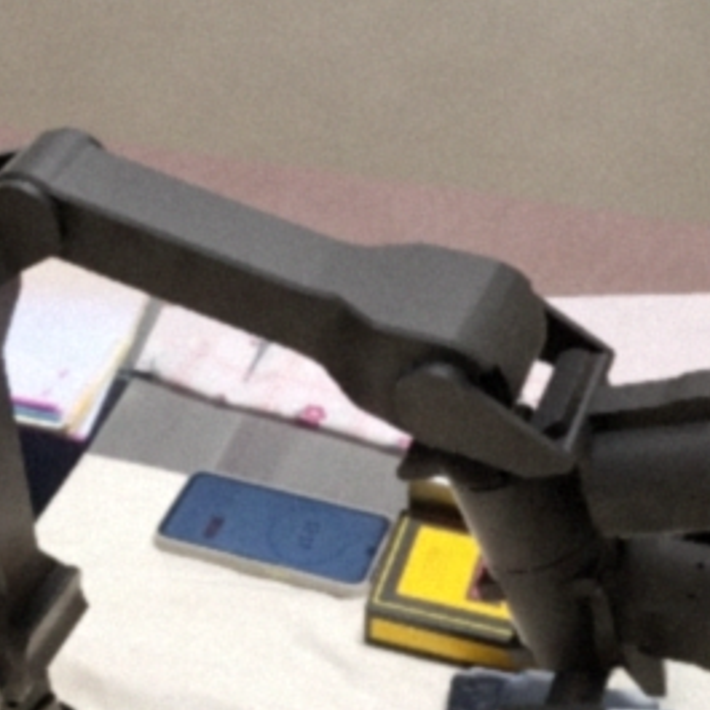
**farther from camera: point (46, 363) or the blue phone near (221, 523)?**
Point (46, 363)

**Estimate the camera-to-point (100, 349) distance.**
About 122.7 cm

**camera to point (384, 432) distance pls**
About 115.5 cm

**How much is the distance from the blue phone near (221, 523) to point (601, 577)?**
About 48.1 cm

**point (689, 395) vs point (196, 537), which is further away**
Point (196, 537)

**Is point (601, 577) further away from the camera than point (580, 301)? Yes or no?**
No

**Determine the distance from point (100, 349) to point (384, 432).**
About 25.4 cm

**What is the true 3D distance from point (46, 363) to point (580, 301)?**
About 46.6 cm

